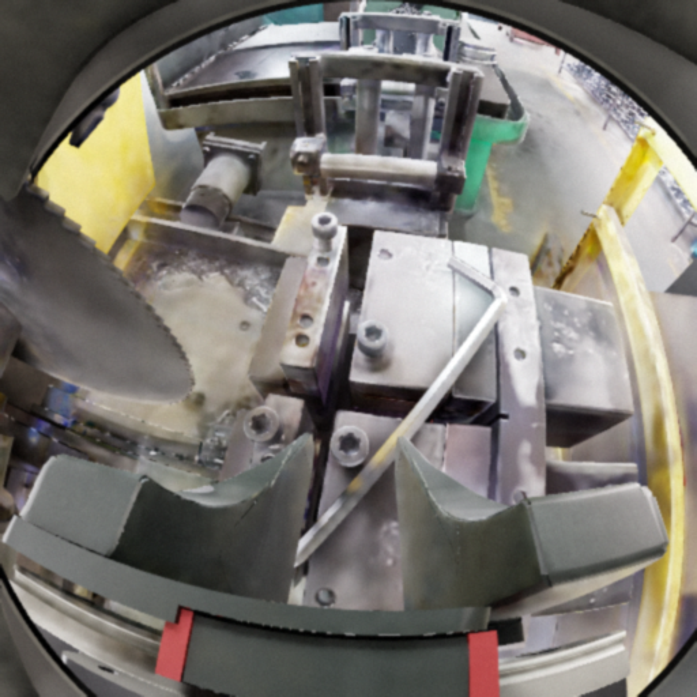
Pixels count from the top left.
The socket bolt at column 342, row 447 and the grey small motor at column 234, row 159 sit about thirty-four inches from each other.
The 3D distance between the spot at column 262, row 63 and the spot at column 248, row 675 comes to seventy-two inches.
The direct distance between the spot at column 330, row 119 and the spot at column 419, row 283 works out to forty-eight inches.
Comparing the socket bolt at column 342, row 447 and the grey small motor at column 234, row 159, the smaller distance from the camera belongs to the socket bolt.
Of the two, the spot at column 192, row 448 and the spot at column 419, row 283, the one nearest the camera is the spot at column 419, row 283.
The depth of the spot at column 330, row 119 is forty-four inches.
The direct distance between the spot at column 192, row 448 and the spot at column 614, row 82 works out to twenty-two inches.
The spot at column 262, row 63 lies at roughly forty-eight inches from the camera.
